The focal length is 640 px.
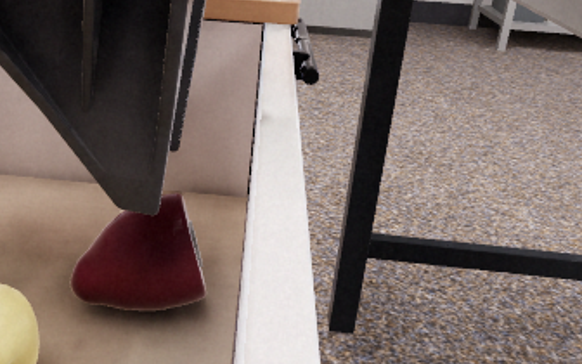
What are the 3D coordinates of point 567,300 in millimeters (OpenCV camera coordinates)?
(426, 183, 1081)

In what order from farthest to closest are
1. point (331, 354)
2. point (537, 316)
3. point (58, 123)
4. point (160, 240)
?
point (537, 316) > point (331, 354) > point (160, 240) > point (58, 123)

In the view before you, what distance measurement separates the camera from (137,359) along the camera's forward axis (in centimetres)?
21.1

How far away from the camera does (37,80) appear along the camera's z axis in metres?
0.166

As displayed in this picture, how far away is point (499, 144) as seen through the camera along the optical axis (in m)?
1.685

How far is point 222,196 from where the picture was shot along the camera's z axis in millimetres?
339

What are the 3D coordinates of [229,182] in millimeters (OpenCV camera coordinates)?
(-33, 0, 338)

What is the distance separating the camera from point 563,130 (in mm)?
1832

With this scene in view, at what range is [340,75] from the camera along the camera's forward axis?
6.960 ft

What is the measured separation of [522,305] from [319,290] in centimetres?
31.0

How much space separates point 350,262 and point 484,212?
21.25 inches

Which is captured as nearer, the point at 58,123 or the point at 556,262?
the point at 58,123

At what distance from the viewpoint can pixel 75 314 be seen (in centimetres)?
22.6

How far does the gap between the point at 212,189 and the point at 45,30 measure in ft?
0.608

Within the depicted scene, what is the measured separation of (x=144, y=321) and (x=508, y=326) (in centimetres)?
86.7

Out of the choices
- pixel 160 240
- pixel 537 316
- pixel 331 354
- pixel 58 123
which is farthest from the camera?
pixel 537 316

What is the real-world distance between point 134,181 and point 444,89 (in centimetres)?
199.8

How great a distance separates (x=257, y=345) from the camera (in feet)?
0.322

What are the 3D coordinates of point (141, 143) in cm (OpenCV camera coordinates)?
(-4.2, -1.1, 17.5)

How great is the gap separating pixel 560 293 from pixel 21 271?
3.321 feet

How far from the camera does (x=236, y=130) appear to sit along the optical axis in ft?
1.067

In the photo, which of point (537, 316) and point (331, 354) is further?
point (537, 316)
